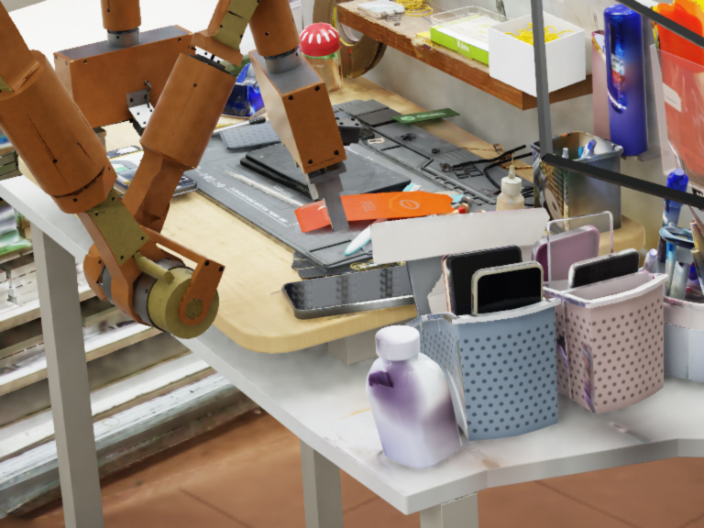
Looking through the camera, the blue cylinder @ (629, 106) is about 2.50 m away.
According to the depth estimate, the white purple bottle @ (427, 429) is 2.20 m from the camera.
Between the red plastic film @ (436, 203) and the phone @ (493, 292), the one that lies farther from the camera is the red plastic film.
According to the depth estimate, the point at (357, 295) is 2.38 m from the camera.
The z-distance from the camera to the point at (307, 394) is 2.36 m.
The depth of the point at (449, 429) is 2.22 m.
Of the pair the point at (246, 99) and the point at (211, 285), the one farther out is the point at (246, 99).
